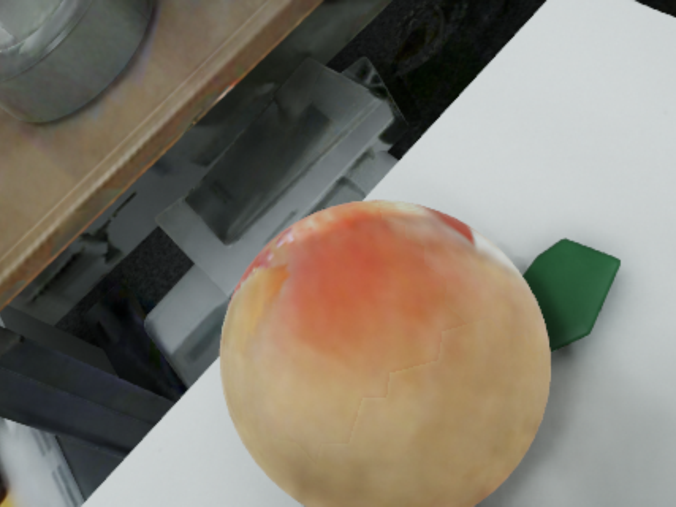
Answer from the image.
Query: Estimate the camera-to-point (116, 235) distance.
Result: 132.3 centimetres
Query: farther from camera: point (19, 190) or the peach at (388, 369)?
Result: point (19, 190)
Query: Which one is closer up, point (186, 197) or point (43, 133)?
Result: point (43, 133)
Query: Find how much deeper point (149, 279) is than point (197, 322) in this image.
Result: 23.3 centimetres
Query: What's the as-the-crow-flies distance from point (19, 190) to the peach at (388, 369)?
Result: 37.3 centimetres
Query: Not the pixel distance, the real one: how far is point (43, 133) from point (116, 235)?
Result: 86.2 centimetres
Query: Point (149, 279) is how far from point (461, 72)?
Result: 57.6 centimetres
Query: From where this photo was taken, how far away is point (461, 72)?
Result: 119.3 centimetres
